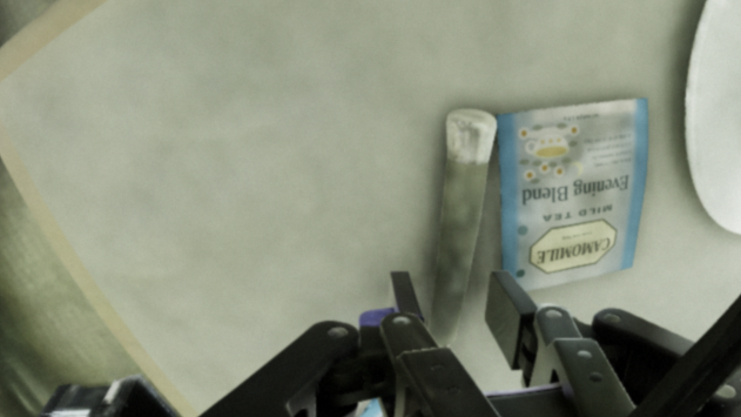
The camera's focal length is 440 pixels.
Query: Need the left-right offset of the surface at (536,286) wrt the fingertips. (in cm)
Result: right: 4.2
Query: left/right distance from the fingertips to the surface at (264,229)
(in cm)
Result: left: 7.0
Query: Tell me the sideways distance I'd have to cover to line up with the surface at (221,192). (in cm)
Result: left: 8.6
Query: The surface at (221,192): how far above or below the gripper axis, as the wrist camera sees it in cm?
Result: up: 3.8
Query: How far is the surface at (264,229) displaced vertically from the end effector's aim, in the end effector frame in cm?
Result: up: 2.3
